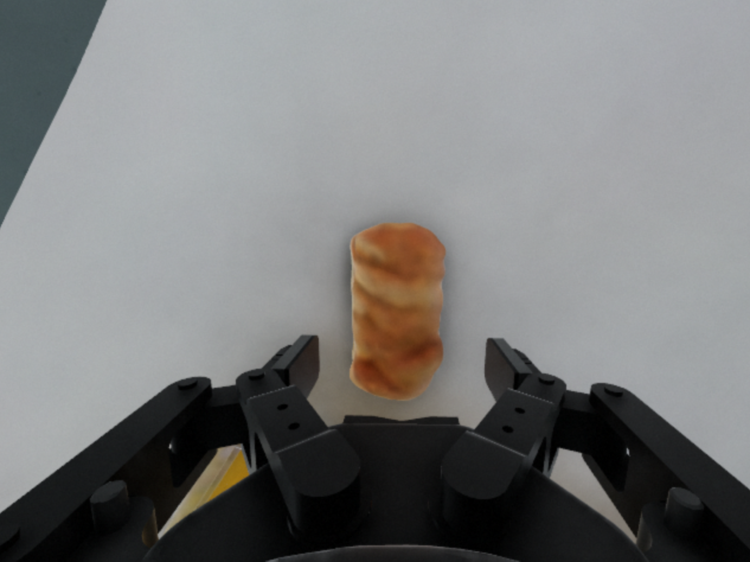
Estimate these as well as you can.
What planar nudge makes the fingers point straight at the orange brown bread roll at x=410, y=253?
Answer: right 4 millimetres, up 45 millimetres
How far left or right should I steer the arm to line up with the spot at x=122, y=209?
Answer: left 181 millimetres
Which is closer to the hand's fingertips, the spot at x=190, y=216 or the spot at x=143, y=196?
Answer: the spot at x=190, y=216
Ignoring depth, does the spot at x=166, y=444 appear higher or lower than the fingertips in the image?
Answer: lower
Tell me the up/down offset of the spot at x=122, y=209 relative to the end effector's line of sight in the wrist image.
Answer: up 71 millimetres
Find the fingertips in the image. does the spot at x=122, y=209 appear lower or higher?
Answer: higher
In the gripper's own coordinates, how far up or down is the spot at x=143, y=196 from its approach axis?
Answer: up 79 millimetres
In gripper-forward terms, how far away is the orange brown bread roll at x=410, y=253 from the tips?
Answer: 30 millimetres
